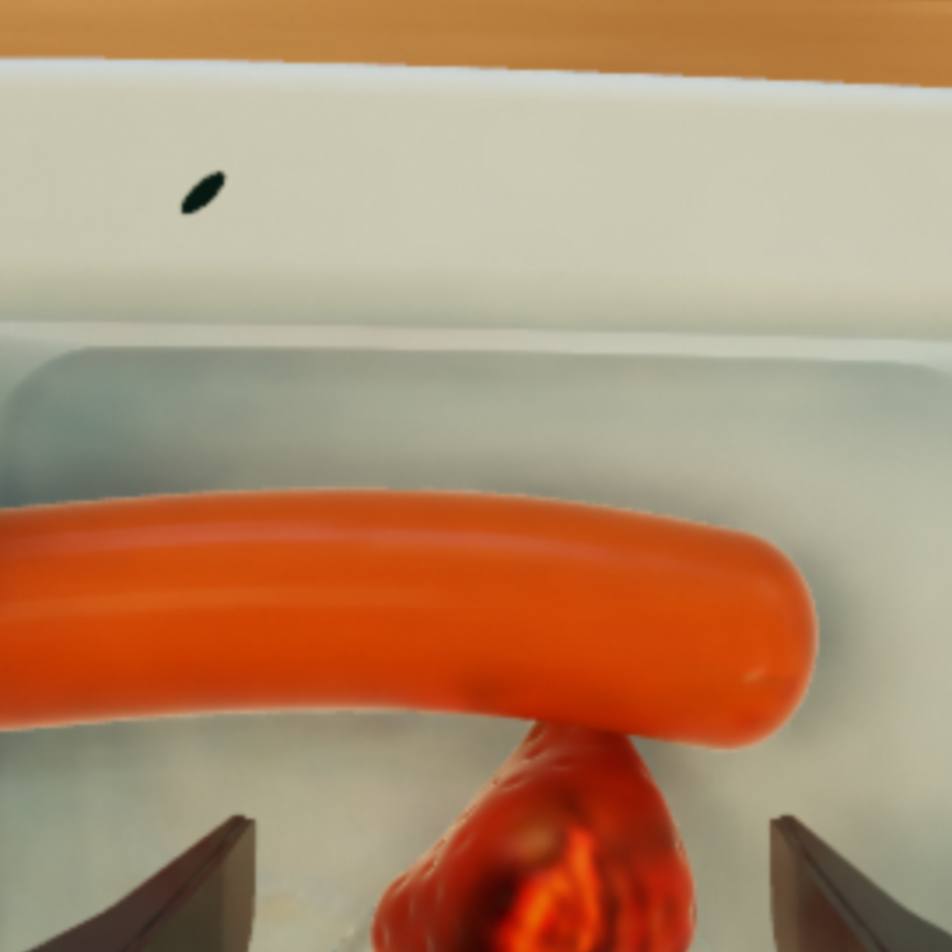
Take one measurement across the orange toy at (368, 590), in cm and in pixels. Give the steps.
Actual span: about 2.7 cm
Endpoints: (365, 710), (371, 487)
Span in pixels = sqrt((371 - 365)^2 + (710 - 487)^2) = 223 px
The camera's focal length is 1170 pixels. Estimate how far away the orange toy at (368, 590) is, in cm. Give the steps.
Distance from the camera = focal length * actual span / span in pixels = 1170 * 2.7 / 223 = 14.2 cm
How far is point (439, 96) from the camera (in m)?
0.10
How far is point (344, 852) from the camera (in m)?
0.17
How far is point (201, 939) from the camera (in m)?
0.11
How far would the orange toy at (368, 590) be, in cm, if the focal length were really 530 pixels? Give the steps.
Distance from the camera = focal length * actual span / span in pixels = 530 * 2.7 / 223 = 6.4 cm
